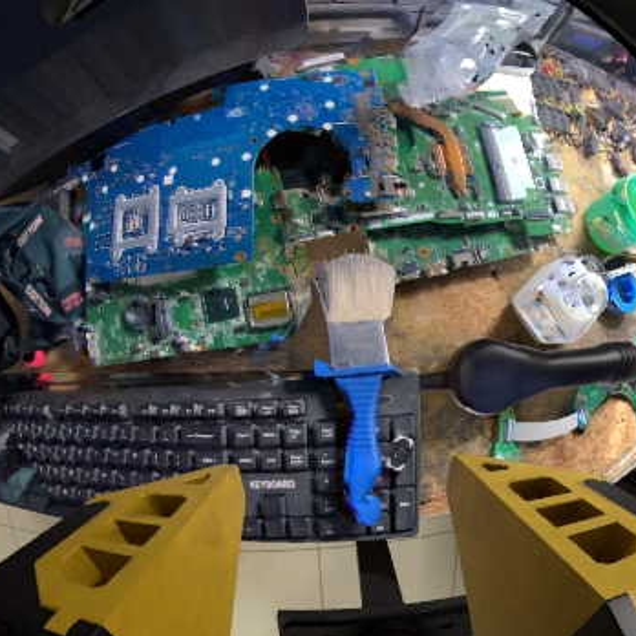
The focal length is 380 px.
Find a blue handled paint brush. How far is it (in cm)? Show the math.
Position in the image: (353, 357)
Opposite edges: (358, 254), (358, 522)
Apparent size = 522 - 254 = 268 px
Physical size ≈ 19.5 cm
Distance from the camera = focal length · physical size / apparent size = 380 · 19.5 / 268 = 27.6 cm
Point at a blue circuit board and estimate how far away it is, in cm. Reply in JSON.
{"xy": [178, 196], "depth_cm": 26.1}
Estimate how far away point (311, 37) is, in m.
0.285
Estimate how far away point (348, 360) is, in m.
0.265
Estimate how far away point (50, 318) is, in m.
0.278
